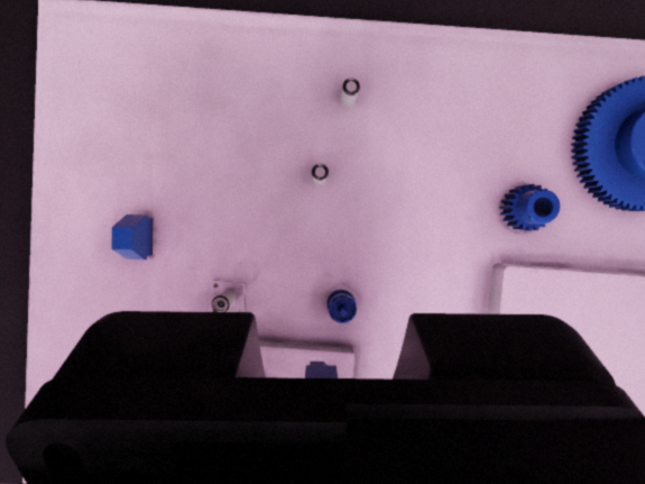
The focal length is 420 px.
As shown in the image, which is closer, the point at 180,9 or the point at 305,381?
the point at 305,381

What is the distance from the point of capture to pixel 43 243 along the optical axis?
0.210m

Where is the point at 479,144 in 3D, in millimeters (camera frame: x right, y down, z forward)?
(77, -48, 209)

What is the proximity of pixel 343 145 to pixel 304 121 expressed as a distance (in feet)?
0.074

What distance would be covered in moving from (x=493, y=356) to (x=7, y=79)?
0.859 feet

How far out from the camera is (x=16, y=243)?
0.216 metres

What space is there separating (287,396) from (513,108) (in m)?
0.210

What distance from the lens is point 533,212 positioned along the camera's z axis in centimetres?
19.0

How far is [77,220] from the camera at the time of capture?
21.0cm

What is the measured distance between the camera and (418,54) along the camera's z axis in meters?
0.207

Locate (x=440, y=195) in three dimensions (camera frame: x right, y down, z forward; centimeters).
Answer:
(5.8, -2.3, 21.0)

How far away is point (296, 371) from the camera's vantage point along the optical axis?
20.5cm

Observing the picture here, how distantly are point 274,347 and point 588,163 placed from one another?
173 millimetres

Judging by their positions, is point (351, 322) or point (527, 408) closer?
point (527, 408)

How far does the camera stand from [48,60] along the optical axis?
0.206 meters

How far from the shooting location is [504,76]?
8.18 inches
